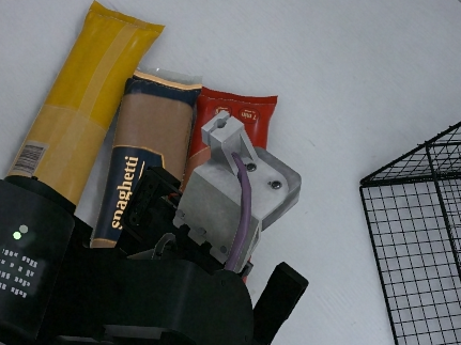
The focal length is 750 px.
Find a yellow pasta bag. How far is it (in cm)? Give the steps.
Location: (77, 126)
Edge pixels: (51, 87), (113, 116)
Size in the image = √((113 - 51)² + (116 - 87)²) = 68 px
Real size ≈ 7.2 cm
Depth = focal length · real size / size in the image = 750 · 7.2 / 68 = 79.4 cm
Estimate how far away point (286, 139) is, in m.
0.800
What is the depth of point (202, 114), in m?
0.772
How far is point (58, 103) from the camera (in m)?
0.764
